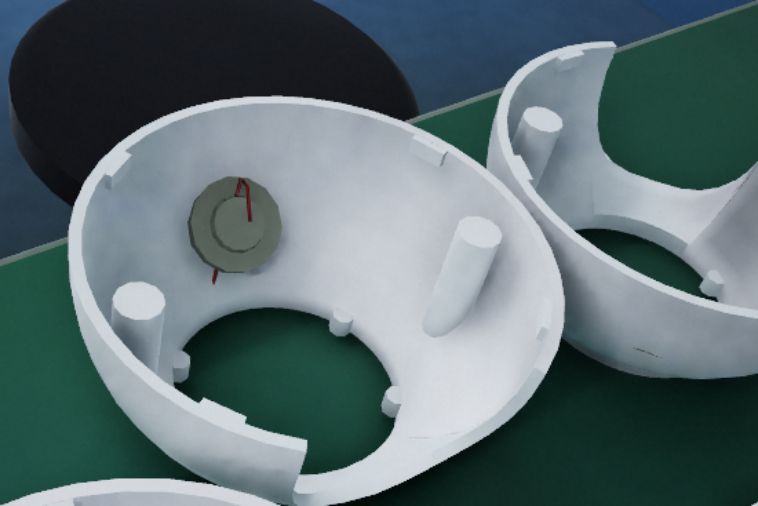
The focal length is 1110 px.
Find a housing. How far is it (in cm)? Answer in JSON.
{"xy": [403, 265], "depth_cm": 20.2}
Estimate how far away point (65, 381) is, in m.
0.190
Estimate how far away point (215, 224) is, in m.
0.196
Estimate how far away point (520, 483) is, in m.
0.190
